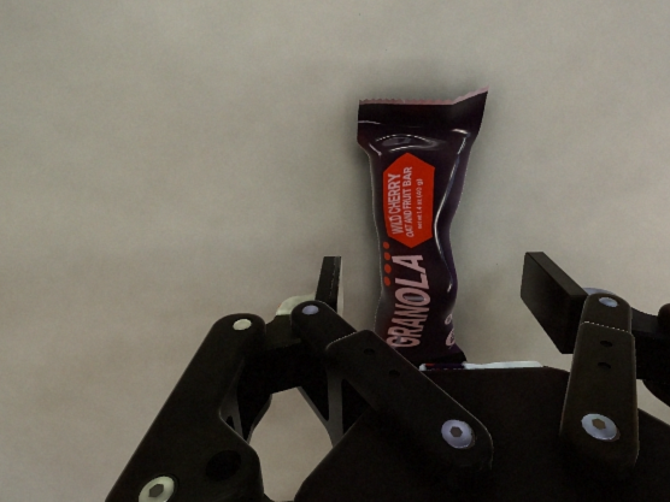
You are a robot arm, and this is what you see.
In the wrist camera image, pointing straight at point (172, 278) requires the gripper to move down.
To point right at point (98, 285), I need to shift one hundred fifty-eight millimetres left and twenty-two millimetres down.
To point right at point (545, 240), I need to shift sixty millimetres right and one millimetre up.
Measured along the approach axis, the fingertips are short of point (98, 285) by twenty-seven millimetres.
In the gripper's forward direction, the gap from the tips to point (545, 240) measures twenty-three millimetres.
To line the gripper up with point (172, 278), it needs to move one hundred twenty-one millimetres left.
